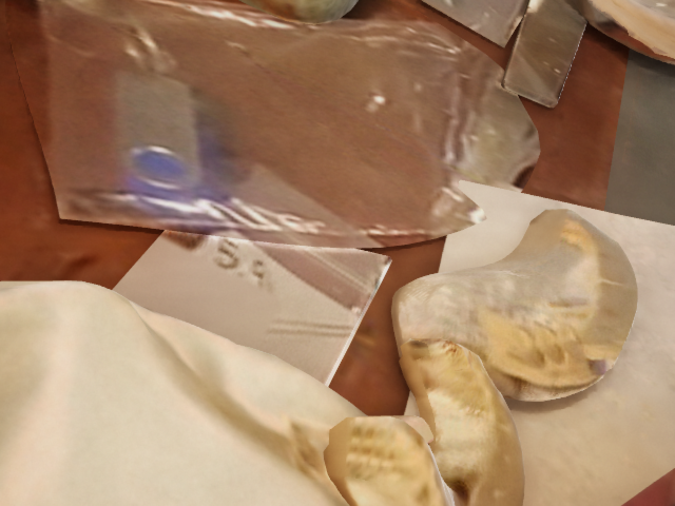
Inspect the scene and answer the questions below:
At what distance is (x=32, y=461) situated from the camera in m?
0.17

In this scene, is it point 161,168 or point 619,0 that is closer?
point 161,168

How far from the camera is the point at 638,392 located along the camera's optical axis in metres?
0.26

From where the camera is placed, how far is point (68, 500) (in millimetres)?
164

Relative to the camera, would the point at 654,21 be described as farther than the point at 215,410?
Yes

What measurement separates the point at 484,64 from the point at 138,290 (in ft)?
0.53

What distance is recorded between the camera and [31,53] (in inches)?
11.15

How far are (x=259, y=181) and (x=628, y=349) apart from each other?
0.12m

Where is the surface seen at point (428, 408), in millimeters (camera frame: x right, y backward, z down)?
(23, -238, 39)

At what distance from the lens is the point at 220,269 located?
0.826 ft

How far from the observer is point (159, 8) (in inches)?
12.16

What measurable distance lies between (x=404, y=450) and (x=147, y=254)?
0.310 feet

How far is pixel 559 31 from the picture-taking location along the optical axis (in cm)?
35.5

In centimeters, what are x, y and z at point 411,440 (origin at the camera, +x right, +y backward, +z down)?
(1.5, -19.1, 3.8)

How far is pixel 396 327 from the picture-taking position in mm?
254

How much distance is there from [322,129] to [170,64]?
0.05m

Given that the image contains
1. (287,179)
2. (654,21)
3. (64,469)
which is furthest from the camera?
(654,21)

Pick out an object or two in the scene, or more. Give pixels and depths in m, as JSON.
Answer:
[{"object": "flat rectangular strip", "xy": [541, 67], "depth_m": 0.338}, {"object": "clear zip bag", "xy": [418, 117], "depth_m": 0.309}, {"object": "dental model", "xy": [577, 322], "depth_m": 0.257}]
